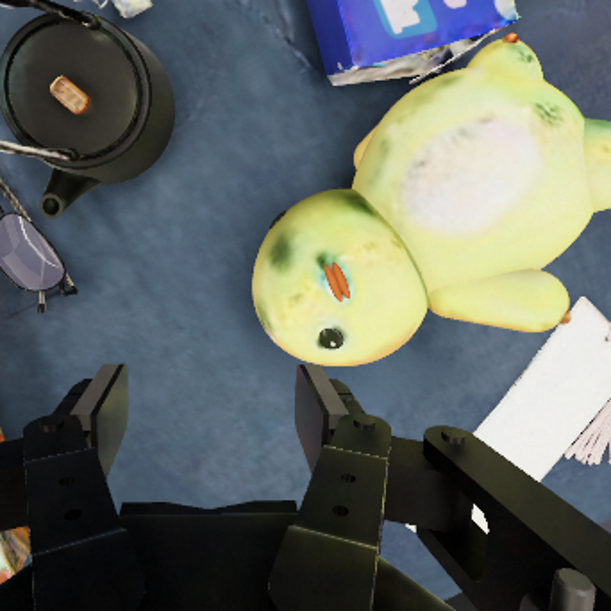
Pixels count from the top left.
In terms of distance to the camera, which is greater: the yellow plush toy seen at (340, 297) or the white bookmark seen at (540, 418)? Tell me briefly. The white bookmark, I'd say.
I'd like to know which is nearer the camera: the black framed eyeglasses seen at (18, 236) or the spot at (190, 406). Tell me briefly. It looks like the black framed eyeglasses seen at (18, 236) is nearer.
camera to the spot at (167, 211) distance pls
(in meters) Tell me briefly. Its depth is about 0.305 m.
In terms of distance to the camera, which is greater: the spot at (492, 127) or the spot at (138, 192)? Tell me briefly. My answer is the spot at (138, 192).
I'm trying to figure out how much farther back the spot at (50, 368) is than the spot at (288, 542). Any idea in meters? Tell me briefly. The spot at (50, 368) is farther by 0.248 m.
What's the range from the camera to the spot at (547, 238) in meters? Tell me briefly. That's 0.249 m.
